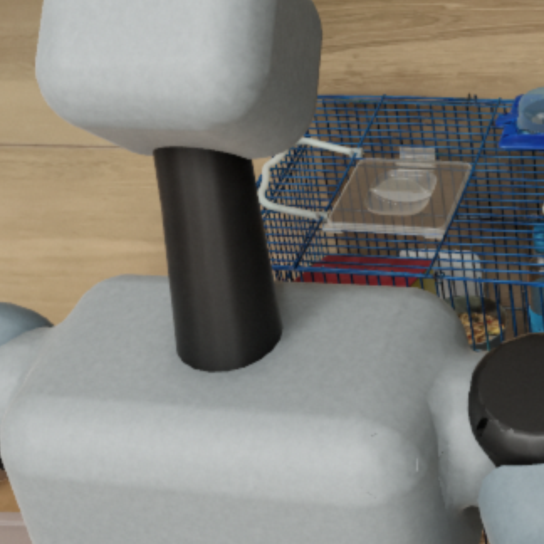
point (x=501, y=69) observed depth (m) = 1.6
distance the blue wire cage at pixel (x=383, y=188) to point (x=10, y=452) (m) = 0.7
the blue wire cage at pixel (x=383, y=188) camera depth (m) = 1.5
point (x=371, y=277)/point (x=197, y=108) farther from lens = point (x=371, y=277)
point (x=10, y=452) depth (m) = 1.0
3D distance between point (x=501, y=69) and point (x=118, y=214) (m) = 0.6
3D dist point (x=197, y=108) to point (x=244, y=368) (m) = 0.2
